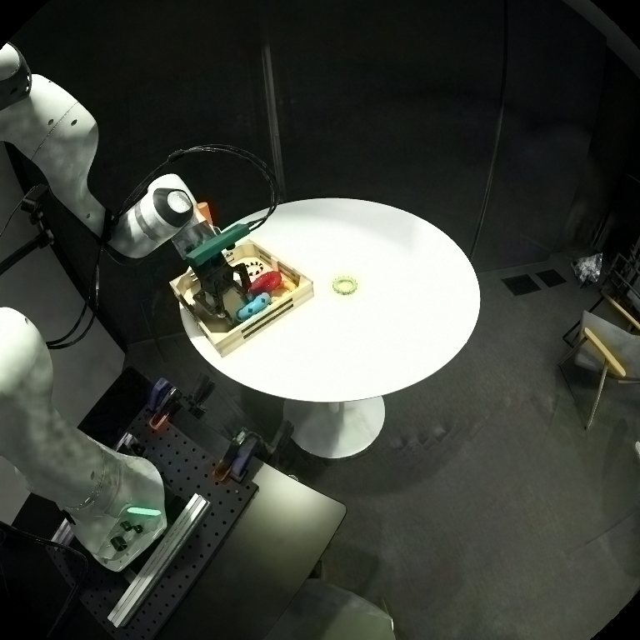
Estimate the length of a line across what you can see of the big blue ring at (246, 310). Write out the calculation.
Actual size ≈ 9.6 cm
Edge pixels: (236, 319), (269, 294)
Size in the image = √((269 − 236)² + (319 − 294)²) = 41 px
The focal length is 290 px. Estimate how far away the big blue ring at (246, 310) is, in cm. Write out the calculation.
Depth = focal length × actual size ÷ size in the image = 290 × 9.6 ÷ 41 = 67.9 cm
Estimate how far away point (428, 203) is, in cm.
177.1
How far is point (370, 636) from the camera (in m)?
0.535
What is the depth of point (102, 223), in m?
0.391
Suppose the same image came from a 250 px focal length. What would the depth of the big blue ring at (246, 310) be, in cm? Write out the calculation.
Depth = focal length × actual size ÷ size in the image = 250 × 9.6 ÷ 41 = 58.5 cm
